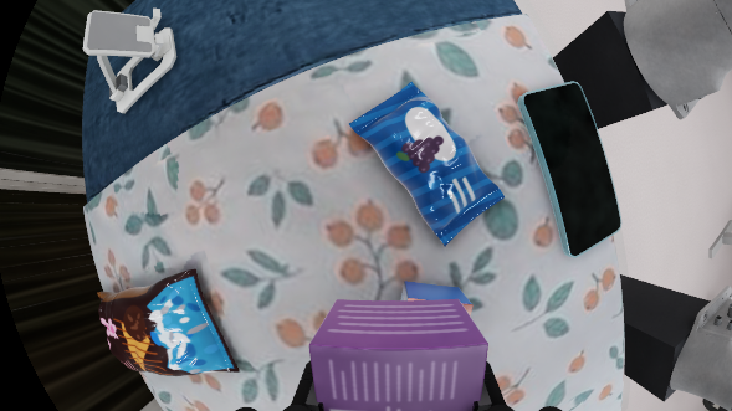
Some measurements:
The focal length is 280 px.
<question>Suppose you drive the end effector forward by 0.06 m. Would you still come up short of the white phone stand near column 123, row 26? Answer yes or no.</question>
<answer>Yes</answer>
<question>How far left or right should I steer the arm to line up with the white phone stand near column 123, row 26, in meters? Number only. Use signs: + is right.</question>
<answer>-0.286</answer>
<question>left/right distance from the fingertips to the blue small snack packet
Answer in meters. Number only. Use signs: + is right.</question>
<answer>0.017</answer>
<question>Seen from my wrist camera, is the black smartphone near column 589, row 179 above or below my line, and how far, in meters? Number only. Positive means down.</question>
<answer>-0.074</answer>
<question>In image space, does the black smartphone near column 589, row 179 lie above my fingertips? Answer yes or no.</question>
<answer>Yes</answer>
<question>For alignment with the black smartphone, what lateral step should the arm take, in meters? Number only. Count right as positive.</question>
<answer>0.174</answer>
